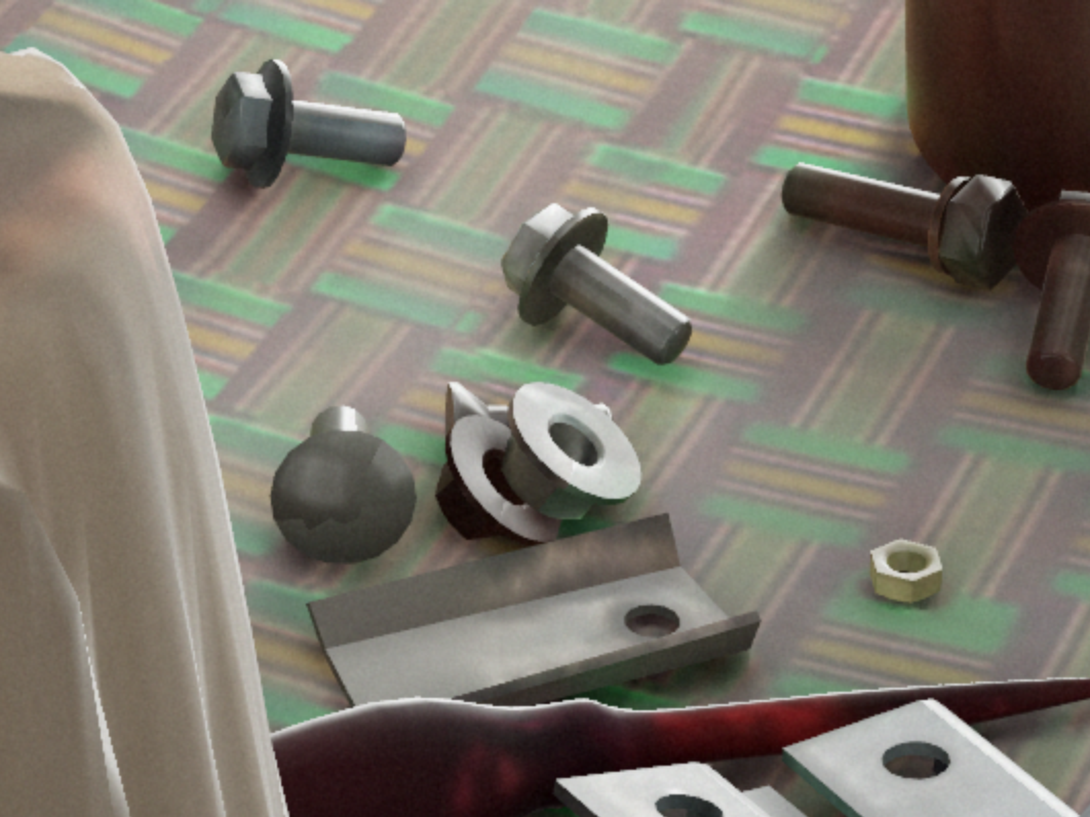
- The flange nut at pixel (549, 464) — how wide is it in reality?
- About 2.5 cm.
